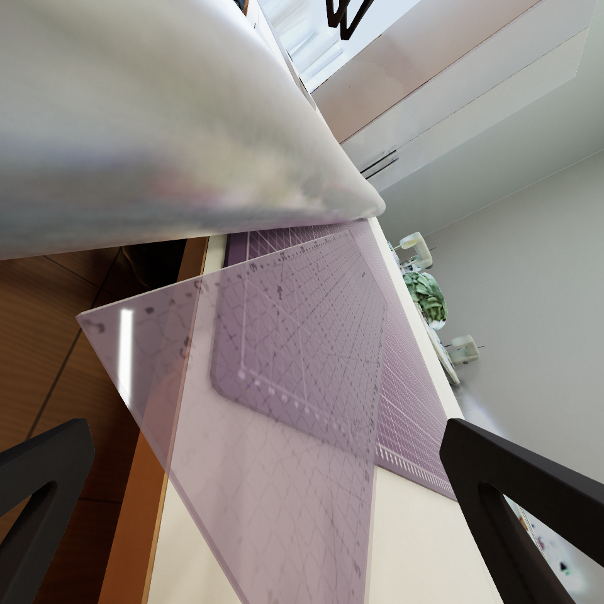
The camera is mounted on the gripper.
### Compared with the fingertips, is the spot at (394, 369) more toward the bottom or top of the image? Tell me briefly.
The spot at (394, 369) is nearer the top of the image than the fingertips.

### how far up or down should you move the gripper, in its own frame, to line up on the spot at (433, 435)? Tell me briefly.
It's 0.23m down in the gripper's frame.

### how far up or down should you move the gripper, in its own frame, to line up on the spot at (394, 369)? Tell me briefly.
Shift 0.14m down.

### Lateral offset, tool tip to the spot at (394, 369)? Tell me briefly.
Estimate: 0.15m to the right.

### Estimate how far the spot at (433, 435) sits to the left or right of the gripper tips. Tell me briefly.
About 0.22m to the right, I think.

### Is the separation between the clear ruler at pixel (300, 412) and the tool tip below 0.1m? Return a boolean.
true

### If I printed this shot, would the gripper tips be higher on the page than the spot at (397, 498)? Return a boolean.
True.

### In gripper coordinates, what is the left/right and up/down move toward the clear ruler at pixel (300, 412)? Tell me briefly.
You'd move 0.02m to the right and 0.03m down.

